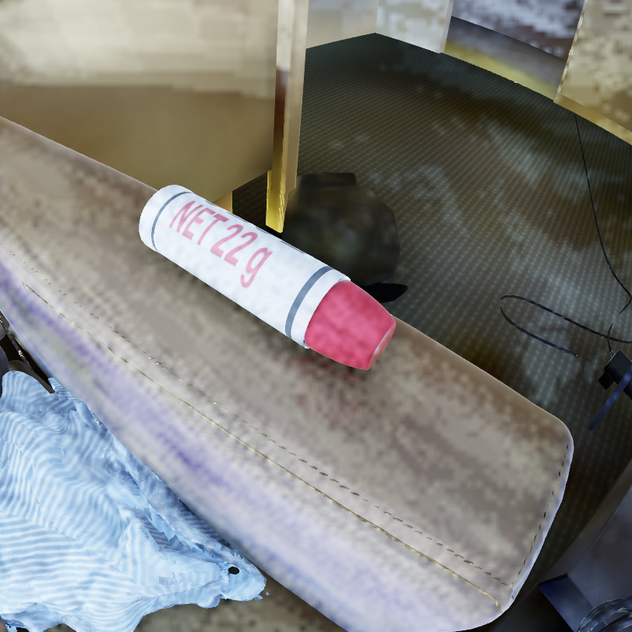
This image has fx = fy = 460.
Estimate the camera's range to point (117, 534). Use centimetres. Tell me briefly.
Roughly 28.8 centimetres from the viewpoint.
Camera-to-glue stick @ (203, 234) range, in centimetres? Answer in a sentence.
The camera is 19.5 centimetres from the glue stick @ (203, 234).
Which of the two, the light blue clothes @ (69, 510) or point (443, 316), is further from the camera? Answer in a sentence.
Point (443, 316) is the more distant one.
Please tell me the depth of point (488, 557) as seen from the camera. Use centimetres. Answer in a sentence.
Point (488, 557) sits about 15.0 centimetres away.
